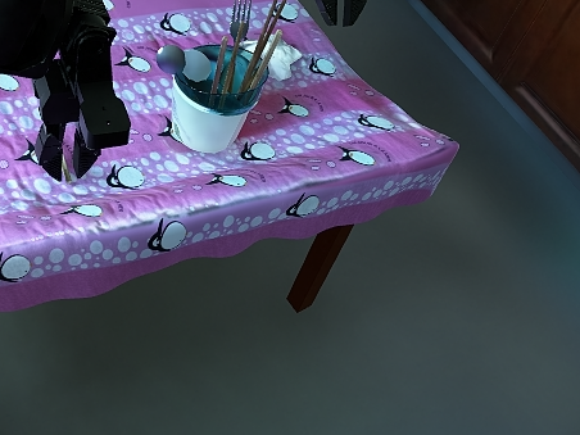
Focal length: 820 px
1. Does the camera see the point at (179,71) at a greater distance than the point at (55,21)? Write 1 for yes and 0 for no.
1
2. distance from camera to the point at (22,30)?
834 mm
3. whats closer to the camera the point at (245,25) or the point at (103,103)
the point at (103,103)
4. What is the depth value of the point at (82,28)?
851 mm
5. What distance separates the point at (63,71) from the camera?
937 mm
